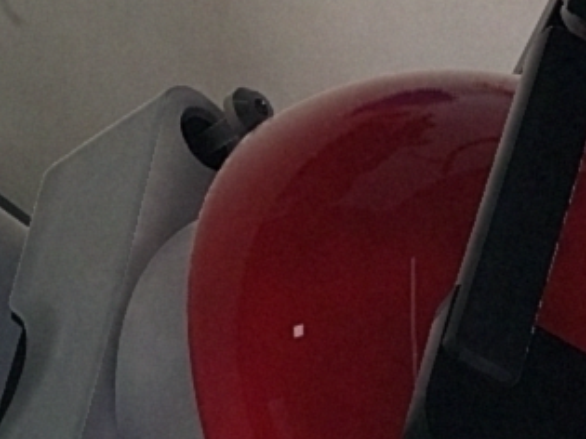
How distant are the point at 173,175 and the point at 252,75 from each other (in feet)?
0.49

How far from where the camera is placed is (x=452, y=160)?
482 millimetres

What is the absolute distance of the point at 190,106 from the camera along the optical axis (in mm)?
529

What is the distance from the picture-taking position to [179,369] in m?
0.49

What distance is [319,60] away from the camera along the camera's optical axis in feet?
2.23

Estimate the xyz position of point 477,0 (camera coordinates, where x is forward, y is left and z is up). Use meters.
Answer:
(0.720, -0.028, 0.033)

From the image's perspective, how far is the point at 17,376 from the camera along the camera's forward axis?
1.692 ft

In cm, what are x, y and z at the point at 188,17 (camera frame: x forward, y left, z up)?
(66.2, 1.4, 2.8)

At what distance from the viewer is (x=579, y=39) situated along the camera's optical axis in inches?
17.98

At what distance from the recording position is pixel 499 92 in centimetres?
49.6

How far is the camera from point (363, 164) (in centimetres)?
48.3

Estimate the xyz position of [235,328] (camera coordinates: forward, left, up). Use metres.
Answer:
(0.476, 0.006, -0.011)

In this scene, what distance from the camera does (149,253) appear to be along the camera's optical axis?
1.671ft

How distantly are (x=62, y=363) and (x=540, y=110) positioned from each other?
7.6 centimetres
